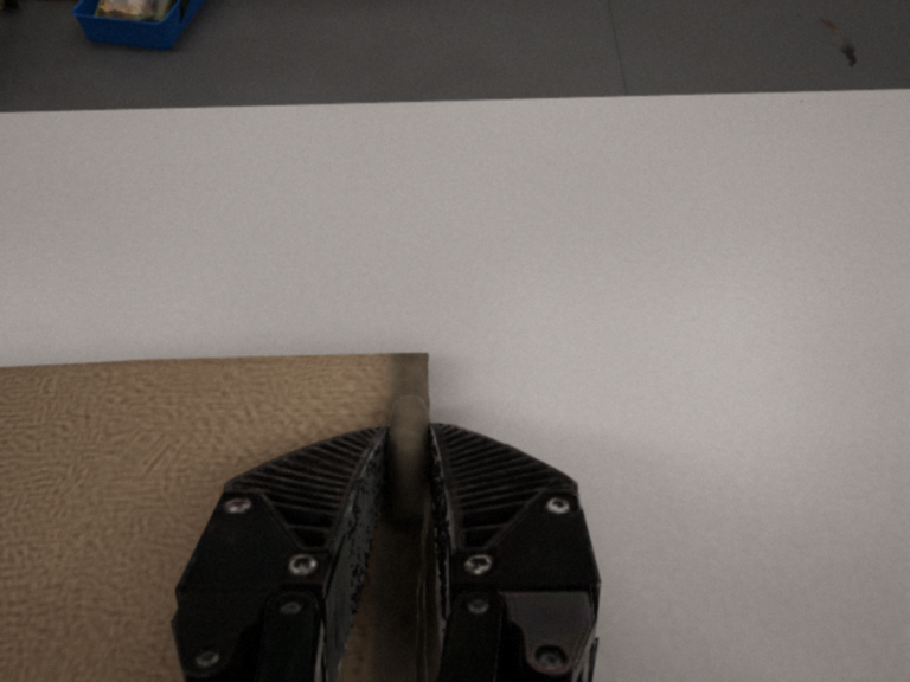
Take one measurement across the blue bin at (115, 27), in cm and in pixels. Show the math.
True span ≈ 22.0 cm
Edge pixels: (80, 25), (186, 25)
Span in the image = 186 − 80 = 106 px
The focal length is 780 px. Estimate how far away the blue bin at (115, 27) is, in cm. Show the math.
Depth = focal length × true span ÷ span in the image = 780 × 22.0 ÷ 106 = 161.9 cm
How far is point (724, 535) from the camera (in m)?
0.212
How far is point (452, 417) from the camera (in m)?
0.235
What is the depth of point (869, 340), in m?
0.250
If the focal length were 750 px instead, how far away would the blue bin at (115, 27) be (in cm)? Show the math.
Depth = focal length × true span ÷ span in the image = 750 × 22.0 ÷ 106 = 155.7 cm
